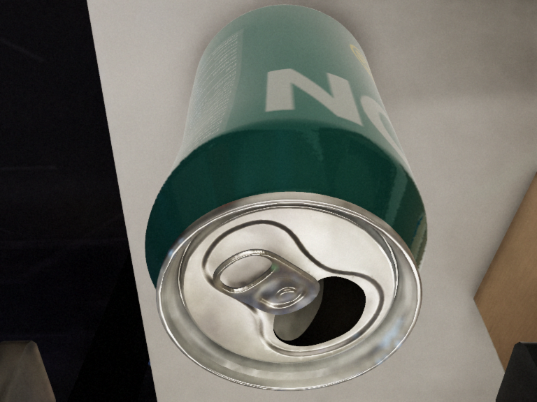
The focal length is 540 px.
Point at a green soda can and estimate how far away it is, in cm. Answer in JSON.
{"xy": [291, 189], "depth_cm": 9.7}
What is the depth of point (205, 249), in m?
0.107
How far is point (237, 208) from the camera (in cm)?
9.6
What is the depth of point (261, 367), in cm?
12.6
